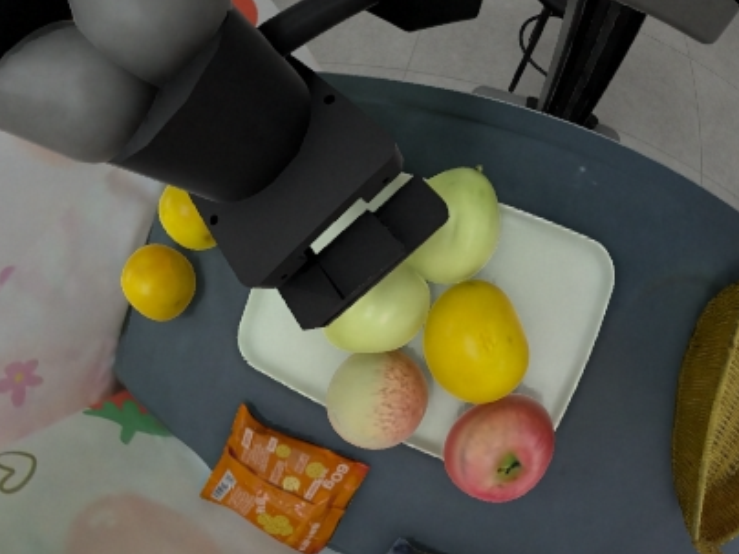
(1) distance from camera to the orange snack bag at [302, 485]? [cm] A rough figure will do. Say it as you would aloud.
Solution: twenty-eight centimetres
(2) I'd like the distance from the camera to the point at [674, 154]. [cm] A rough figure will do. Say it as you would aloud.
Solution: eighty-one centimetres
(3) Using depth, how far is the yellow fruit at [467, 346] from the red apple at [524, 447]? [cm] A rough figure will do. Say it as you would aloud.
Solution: eight centimetres
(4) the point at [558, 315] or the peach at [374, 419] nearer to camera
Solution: the peach at [374, 419]
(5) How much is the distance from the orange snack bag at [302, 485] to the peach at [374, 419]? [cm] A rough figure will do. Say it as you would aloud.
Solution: fourteen centimetres
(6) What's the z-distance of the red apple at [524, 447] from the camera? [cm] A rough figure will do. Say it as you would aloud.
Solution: nineteen centimetres
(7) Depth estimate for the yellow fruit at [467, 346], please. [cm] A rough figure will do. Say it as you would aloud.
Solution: twenty centimetres
